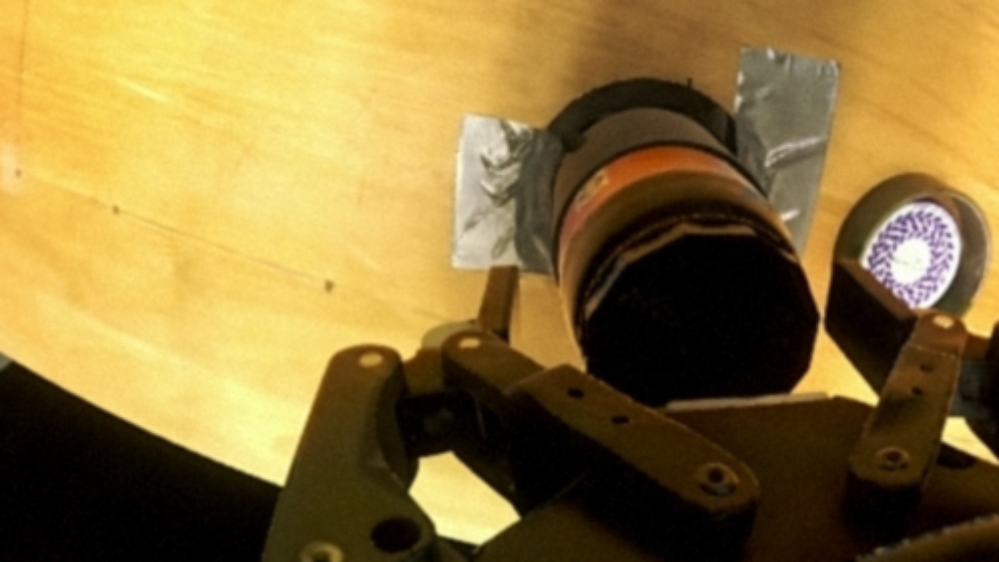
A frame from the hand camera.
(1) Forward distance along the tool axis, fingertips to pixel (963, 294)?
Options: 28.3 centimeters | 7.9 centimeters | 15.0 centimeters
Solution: 7.9 centimeters
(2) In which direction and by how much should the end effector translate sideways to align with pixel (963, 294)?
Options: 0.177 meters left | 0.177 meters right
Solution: 0.177 meters right
